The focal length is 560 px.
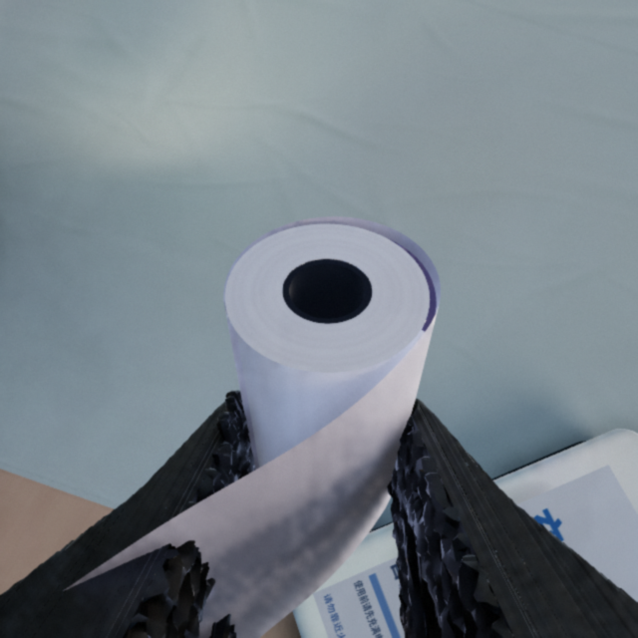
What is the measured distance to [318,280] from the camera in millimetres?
77

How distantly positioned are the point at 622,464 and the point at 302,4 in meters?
0.308

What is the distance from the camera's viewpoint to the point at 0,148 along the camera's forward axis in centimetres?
28.6

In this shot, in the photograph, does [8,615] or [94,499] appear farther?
[94,499]

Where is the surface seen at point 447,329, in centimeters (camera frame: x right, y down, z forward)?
(5.9, 0.5, 25.6)

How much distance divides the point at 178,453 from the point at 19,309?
0.695ft

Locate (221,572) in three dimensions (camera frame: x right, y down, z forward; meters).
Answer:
(-0.012, 0.031, 0.067)

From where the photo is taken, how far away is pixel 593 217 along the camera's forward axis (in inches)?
11.26

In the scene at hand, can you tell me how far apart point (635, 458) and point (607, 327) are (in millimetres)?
74

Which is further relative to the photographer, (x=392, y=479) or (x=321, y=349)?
(x=392, y=479)

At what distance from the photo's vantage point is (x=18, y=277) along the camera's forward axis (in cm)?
25.6

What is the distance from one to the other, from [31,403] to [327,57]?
0.244m

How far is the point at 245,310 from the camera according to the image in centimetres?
6.9

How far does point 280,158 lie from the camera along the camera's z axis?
0.292m

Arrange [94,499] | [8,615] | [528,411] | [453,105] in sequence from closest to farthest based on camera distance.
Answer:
[8,615] < [94,499] < [528,411] < [453,105]

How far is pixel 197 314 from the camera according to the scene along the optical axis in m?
0.253

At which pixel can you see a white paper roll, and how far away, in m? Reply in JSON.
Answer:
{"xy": [330, 461], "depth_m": 0.066}

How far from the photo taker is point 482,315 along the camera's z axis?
26.0cm
